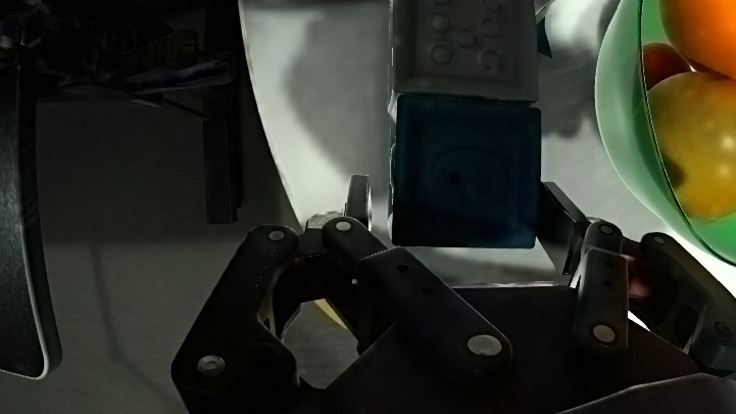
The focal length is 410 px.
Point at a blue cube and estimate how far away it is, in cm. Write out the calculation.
Pixel: (469, 180)
Endpoints: (389, 170), (540, 175)
Apparent size = sqrt((540 - 389)^2 + (175 - 170)^2) = 151 px
Actual size: about 5.8 cm
Distance from the camera = focal length * actual size / apparent size = 410 * 5.8 / 151 = 15.7 cm
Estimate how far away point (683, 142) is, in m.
0.113
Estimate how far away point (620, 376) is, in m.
0.068
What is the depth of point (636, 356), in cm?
7.2
